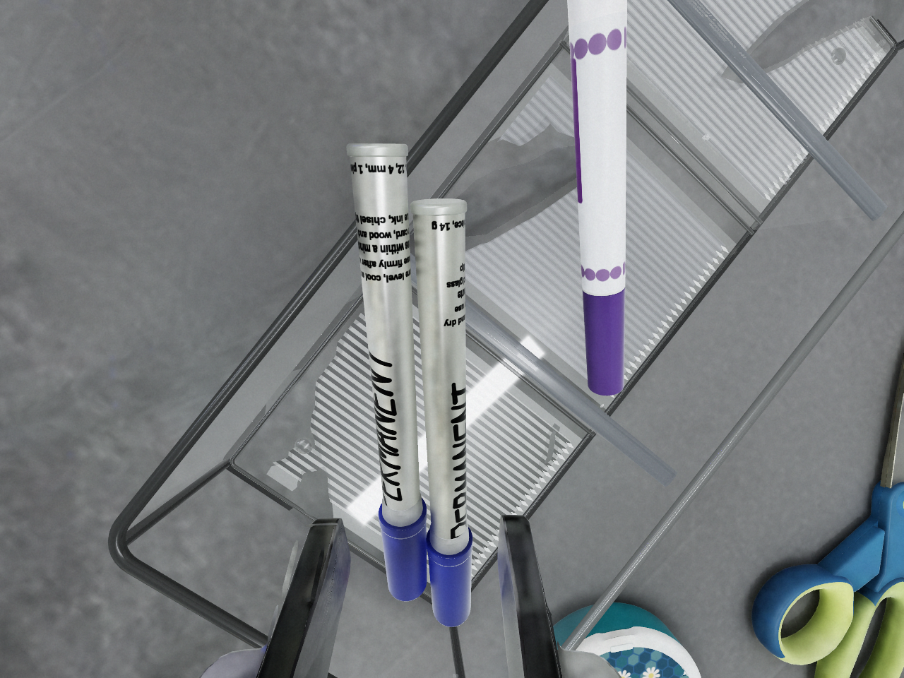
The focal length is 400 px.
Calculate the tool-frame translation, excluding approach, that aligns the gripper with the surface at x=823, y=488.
Aligning the claw with the surface at x=823, y=488 in the gripper's frame takes 0.191 m to the right and 0.064 m down.
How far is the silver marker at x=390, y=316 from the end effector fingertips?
Distance is 0.059 m.
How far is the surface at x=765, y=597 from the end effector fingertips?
Distance is 0.191 m.
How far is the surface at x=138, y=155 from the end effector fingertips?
Distance is 0.166 m.
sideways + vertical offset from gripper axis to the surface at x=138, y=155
Shift 0.107 m to the left and 0.083 m up.
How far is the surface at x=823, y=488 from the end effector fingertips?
Distance is 0.212 m.
